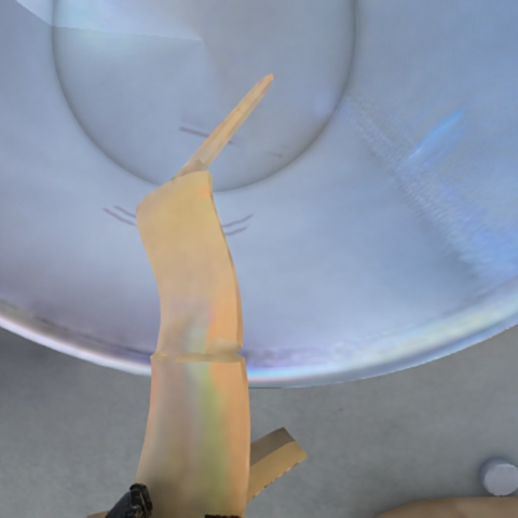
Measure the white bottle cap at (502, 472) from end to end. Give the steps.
Actual size ≈ 3.7 cm
Endpoints: (486, 488), (512, 463)
Size in the image = √((512 − 486)² + (488 − 463)²) = 36 px
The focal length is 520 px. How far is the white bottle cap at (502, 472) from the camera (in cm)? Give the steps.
Depth = focal length × actual size / size in the image = 520 × 3.7 / 36 = 53.4 cm
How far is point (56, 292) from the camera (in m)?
0.156
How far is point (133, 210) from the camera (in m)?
0.320
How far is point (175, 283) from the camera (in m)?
0.089
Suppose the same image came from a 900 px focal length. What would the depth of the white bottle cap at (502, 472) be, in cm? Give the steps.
Depth = focal length × actual size / size in the image = 900 × 3.7 / 36 = 92.5 cm
